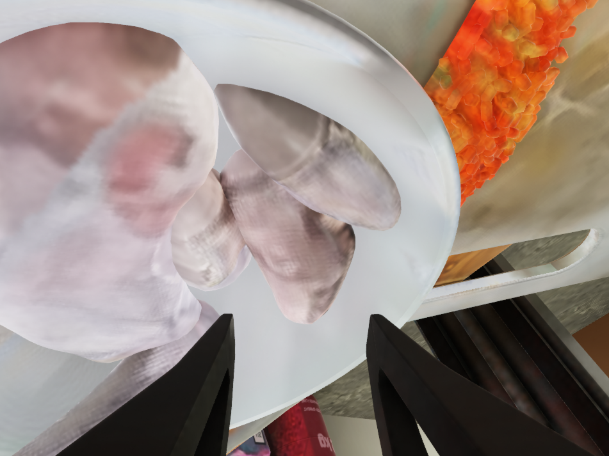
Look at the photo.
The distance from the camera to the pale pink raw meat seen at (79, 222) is 0.094 m.
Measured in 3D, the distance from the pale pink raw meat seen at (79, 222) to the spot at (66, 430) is 0.079 m.
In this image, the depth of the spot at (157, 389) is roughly 0.073 m.
